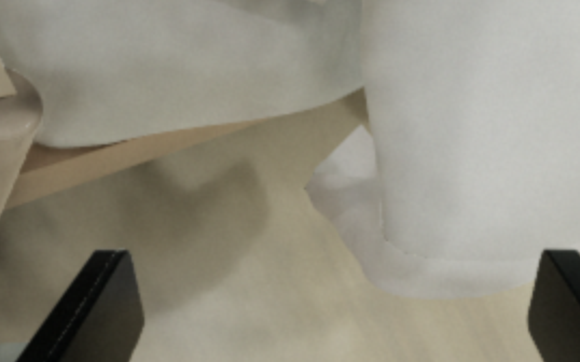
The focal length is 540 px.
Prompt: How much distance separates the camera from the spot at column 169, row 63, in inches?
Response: Along the camera's viewing axis, the spot at column 169, row 63 is 14.6 inches out.

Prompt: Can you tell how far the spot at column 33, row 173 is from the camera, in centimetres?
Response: Looking through the camera, the spot at column 33, row 173 is about 47.4 centimetres away.

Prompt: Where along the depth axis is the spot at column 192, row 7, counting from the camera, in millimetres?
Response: The camera is separated from the spot at column 192, row 7 by 321 millimetres.

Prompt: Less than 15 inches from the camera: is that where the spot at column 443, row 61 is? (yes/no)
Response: yes

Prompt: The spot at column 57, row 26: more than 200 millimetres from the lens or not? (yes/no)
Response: yes

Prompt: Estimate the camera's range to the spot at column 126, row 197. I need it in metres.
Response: The z-distance from the camera to the spot at column 126, row 197 is 0.902 metres.

